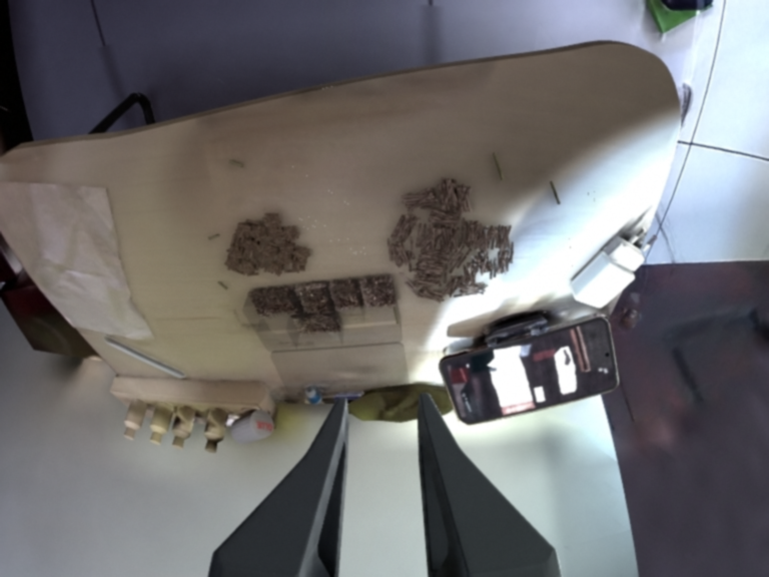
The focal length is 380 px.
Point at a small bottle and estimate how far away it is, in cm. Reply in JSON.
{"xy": [180, 429], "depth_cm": 38.4}
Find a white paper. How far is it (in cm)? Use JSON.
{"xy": [54, 215], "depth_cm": 23.2}
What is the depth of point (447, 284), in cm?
29.2
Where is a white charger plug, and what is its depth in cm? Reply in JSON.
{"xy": [608, 265], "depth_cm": 25.4}
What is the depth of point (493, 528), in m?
0.066
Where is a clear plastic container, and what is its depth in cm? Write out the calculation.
Location: (344, 363)
Edge pixels: (265, 347), (401, 332)
Size in the image = √((401 − 265)² + (347 − 332)²) = 137 px
Physical size ≈ 12.2 cm
Depth = focal length × physical size / size in the image = 380 × 12.2 / 137 = 33.8 cm
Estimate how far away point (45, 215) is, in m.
0.231
